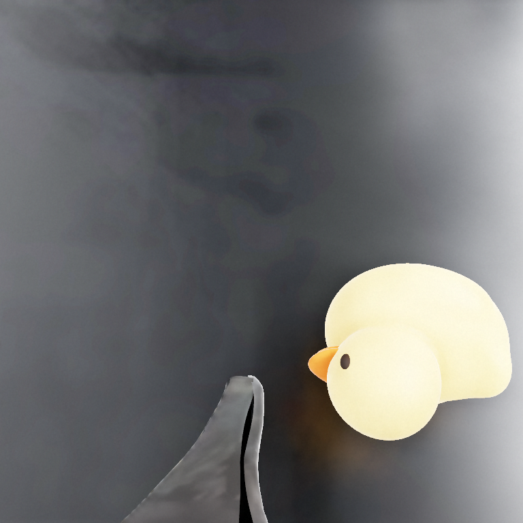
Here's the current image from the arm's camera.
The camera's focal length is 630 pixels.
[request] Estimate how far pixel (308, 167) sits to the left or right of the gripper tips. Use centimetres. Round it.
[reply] 2 centimetres left
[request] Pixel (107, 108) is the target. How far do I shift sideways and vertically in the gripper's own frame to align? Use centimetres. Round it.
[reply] 9 centimetres left, then 4 centimetres up
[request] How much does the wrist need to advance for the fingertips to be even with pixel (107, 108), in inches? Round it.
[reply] 5 inches
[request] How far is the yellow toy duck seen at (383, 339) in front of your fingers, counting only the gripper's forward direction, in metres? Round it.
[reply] 0.04 metres
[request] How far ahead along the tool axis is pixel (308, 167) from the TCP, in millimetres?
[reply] 123 millimetres
